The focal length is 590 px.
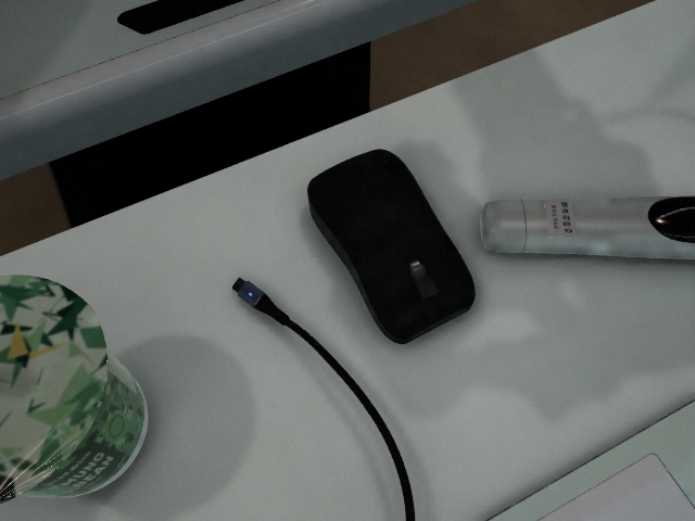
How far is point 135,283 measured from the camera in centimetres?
36.4

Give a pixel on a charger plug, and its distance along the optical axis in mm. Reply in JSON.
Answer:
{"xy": [258, 302], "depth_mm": 345}

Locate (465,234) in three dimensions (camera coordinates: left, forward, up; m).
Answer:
(-0.074, 0.374, 0.016)

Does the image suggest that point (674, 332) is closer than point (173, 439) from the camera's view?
No

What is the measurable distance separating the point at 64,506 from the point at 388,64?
128.2 cm

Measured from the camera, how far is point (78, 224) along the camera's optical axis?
0.905m

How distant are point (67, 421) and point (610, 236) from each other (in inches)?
11.70

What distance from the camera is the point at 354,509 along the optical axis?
30.5cm

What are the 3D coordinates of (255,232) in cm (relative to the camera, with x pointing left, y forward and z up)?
(5.8, 37.8, 1.8)

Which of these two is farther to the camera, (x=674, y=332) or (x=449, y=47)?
(x=449, y=47)

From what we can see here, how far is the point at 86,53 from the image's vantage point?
45.4 cm

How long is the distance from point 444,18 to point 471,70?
0.579 feet

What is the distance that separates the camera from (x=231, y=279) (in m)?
0.364

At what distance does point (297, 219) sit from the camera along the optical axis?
15.01 inches

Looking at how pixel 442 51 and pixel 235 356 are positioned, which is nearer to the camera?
pixel 235 356

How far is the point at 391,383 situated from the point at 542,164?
0.595 feet

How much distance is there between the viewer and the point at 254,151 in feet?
3.141

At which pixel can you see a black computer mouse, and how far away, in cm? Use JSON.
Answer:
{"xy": [430, 278], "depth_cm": 33.1}

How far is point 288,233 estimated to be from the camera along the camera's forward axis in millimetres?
377
